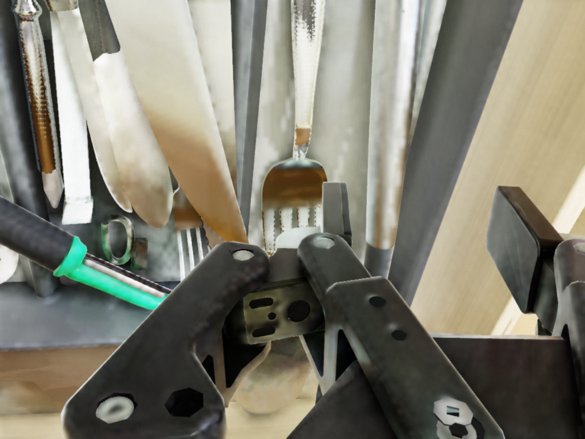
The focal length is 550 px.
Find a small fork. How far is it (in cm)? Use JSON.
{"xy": [186, 210], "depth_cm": 31.1}
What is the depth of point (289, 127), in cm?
29.5
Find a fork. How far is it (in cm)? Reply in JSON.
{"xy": [287, 190], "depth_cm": 31.8}
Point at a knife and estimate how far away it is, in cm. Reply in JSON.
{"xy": [194, 144], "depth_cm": 25.7}
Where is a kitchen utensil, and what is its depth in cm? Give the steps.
Pixel: (389, 133)
Edge pixels: (369, 136), (408, 140)
Apparent size = √((408 - 369)² + (140 - 136)²) = 39 px
True size ≈ 1.9 cm
Distance = focal length · true size / apparent size = 550 · 1.9 / 39 = 26.8 cm
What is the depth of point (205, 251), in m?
0.337
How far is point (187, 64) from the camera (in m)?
0.234
